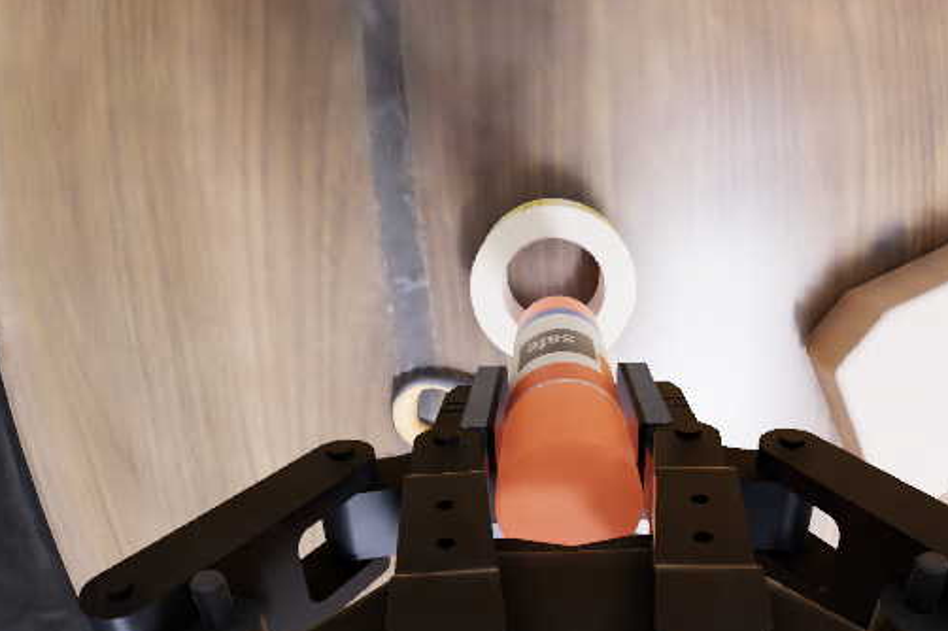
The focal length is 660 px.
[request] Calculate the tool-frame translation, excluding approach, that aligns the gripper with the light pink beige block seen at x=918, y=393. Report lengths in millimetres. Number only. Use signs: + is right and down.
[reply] (+154, +33)
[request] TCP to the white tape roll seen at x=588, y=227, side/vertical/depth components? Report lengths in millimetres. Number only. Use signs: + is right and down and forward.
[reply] (+11, -29, +99)
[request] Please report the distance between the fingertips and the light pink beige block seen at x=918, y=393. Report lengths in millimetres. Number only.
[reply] 179
